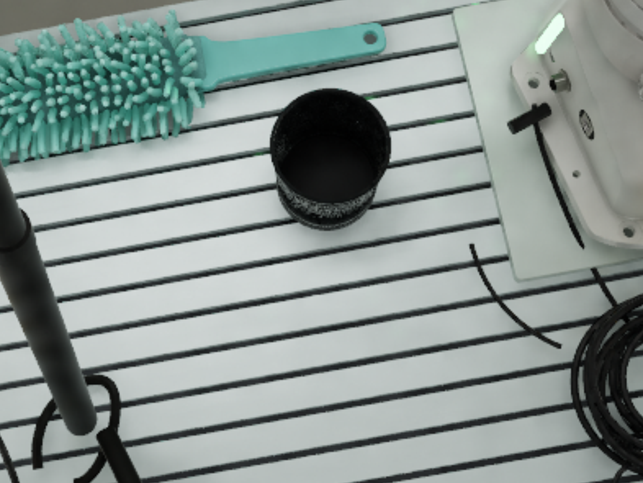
What's the distance from my viewpoint to the bin at pixel <337, 133>, in centimetres?
Answer:
98.7 cm
Roughly how far is the bin at pixel <337, 133> from the teal duster at pixel <89, 99> in the actual scene, in centimetres?
Answer:
19.5 cm
quick q: the teal duster at pixel <89, 99> under 210 cm from the cam?
Answer:
yes
What's the camera depth reading for the spot at pixel <241, 465>, in centimetres?
Answer:
94.7 cm
i need the depth for the spot at pixel <220, 90>
Report lengths in centimetres.
Answer:
101.6 cm
